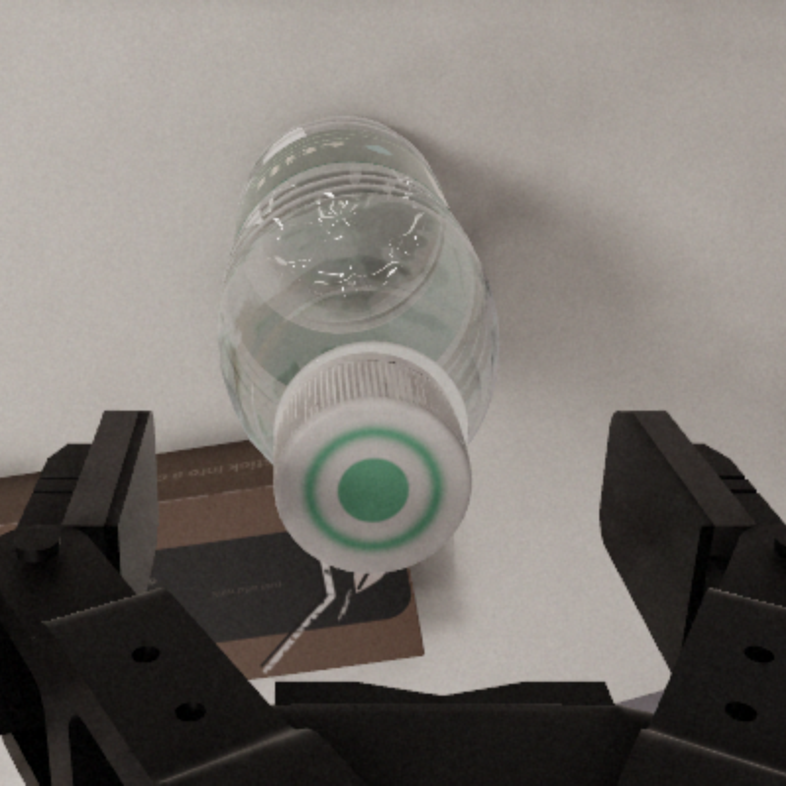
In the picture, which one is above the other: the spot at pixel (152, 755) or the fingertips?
The fingertips.
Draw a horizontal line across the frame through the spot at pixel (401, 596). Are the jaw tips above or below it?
Above.
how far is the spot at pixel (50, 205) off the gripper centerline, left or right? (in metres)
0.083 m left.
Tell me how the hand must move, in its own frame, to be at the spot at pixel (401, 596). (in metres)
0.022 m right / 0.115 m down / 0.144 m forward.
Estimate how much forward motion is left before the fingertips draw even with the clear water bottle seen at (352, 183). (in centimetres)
8.3 cm.
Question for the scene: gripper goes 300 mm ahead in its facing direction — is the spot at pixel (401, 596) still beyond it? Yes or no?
No.
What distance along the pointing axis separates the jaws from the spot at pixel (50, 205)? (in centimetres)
17.9 cm.
